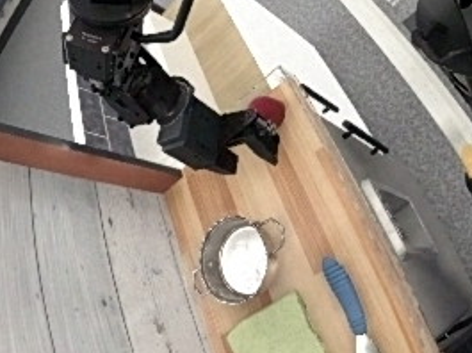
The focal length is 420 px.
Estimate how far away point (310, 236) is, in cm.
42.5
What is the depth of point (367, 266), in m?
0.376
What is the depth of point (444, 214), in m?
0.864
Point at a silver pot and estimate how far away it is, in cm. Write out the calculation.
Position in the image: (239, 266)
Edge pixels: (226, 302), (249, 221)
Apparent size = √((249 − 226)² + (302 − 221)²) = 84 px
Physical size ≈ 9.7 cm
Distance from the camera = focal length × physical size ÷ apparent size = 420 × 9.7 ÷ 84 = 48.5 cm
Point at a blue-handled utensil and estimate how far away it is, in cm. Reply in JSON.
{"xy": [333, 279], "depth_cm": 38.0}
